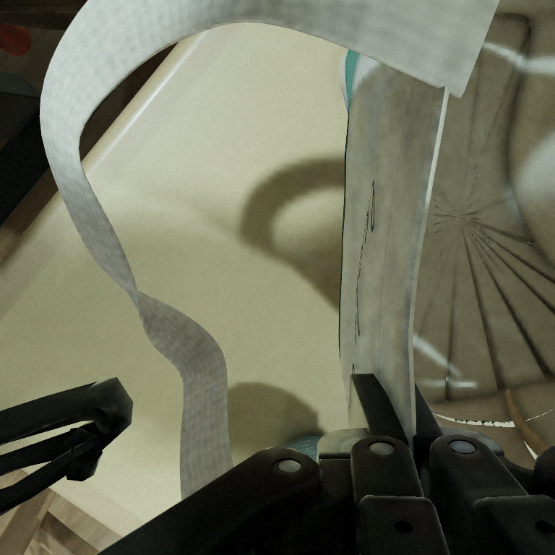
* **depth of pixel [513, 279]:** 470 millimeters.
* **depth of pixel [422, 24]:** 113 millimeters.
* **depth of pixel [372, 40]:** 113 millimeters.
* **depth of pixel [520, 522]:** 92 millimeters.
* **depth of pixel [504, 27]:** 436 millimeters.
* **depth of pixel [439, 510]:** 121 millimeters.
